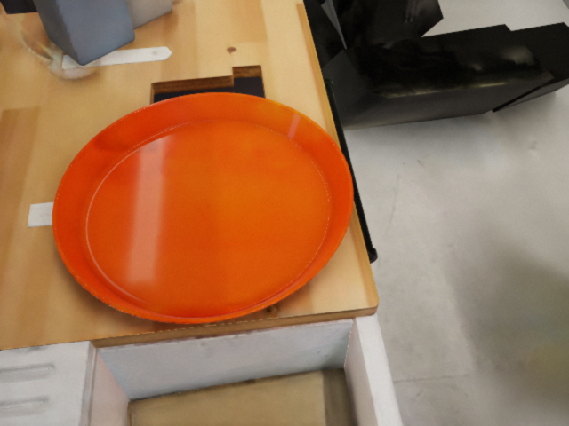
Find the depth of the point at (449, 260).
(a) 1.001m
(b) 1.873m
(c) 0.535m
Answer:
a
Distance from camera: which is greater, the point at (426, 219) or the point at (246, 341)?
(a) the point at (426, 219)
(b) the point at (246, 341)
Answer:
a
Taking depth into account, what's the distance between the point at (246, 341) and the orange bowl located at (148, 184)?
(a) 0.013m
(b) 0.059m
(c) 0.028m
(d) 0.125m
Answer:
d
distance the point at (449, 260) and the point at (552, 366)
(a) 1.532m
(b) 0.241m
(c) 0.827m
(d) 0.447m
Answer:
b
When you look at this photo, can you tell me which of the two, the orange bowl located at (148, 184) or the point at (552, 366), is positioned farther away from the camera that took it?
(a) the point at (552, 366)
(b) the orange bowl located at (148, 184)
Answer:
a
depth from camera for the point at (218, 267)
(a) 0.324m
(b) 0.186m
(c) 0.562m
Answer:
a
